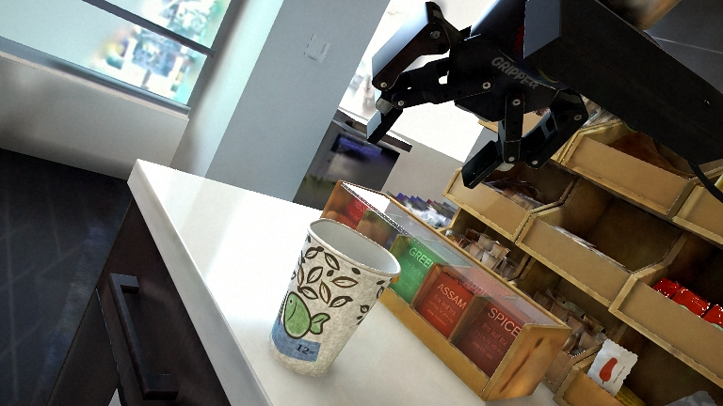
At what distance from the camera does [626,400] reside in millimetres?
669

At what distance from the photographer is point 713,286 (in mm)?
705

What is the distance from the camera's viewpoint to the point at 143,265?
68.9 cm

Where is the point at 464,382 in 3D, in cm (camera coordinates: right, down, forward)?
(11.2, 19.6, 58.9)

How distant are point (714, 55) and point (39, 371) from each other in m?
1.714

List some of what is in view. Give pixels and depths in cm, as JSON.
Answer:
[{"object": "white sachet", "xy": [610, 374], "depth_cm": 63.1}, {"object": "wooden tea box", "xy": [490, 307], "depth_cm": 58.5}]

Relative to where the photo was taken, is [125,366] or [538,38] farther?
[125,366]

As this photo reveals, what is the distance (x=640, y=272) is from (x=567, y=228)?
18.6 cm

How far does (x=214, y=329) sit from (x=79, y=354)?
0.430m

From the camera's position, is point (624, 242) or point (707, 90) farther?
point (624, 242)

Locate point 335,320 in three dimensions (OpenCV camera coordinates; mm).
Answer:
(-21, 95, 437)

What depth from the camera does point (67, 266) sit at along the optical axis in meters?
2.014

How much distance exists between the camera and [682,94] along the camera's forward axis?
268 mm

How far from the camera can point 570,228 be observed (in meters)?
0.825

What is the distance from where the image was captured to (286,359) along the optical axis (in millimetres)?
451

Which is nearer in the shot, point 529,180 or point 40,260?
point 529,180

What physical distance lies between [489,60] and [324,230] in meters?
0.220

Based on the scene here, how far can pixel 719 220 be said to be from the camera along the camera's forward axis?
0.590m
